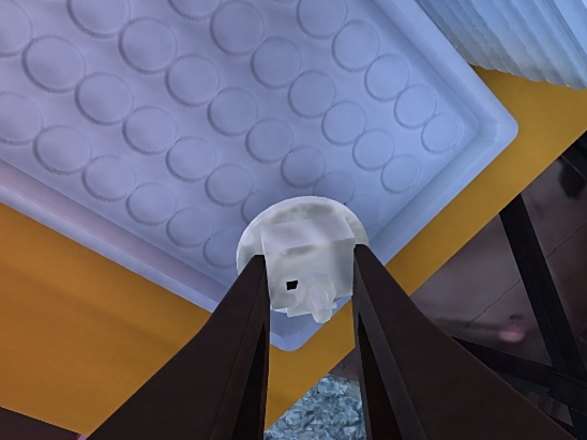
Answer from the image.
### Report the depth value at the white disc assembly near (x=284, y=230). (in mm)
109mm.

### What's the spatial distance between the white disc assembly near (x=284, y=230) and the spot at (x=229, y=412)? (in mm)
46mm.

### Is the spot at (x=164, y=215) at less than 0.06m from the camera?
No.

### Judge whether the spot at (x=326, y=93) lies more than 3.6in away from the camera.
Yes.

